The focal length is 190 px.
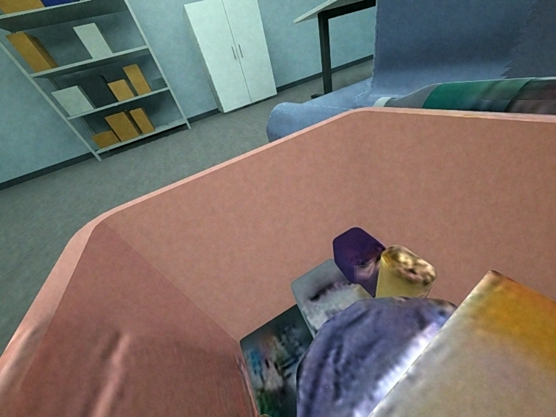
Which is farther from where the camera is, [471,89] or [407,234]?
[407,234]

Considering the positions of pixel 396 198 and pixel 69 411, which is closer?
pixel 69 411

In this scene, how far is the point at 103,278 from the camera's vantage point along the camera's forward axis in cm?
11.6

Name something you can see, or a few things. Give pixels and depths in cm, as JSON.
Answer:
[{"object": "yellow block", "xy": [406, 281], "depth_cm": 17.3}]

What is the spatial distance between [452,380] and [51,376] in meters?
0.18

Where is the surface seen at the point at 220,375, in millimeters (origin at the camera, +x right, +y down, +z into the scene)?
(-53, 153, 177)

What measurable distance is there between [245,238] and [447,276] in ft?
0.67

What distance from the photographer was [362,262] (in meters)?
0.20

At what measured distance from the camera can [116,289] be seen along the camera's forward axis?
4.76 inches

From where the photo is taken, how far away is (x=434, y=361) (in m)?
0.11

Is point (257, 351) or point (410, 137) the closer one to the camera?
point (410, 137)

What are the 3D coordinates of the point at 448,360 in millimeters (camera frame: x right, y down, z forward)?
(93, 84, 106)

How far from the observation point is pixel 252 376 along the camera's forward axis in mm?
222

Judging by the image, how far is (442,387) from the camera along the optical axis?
0.10m

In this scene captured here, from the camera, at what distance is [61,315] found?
8.3 centimetres

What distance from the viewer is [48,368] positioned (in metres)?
0.07

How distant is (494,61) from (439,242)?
0.782 feet

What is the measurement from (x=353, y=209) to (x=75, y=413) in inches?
10.35
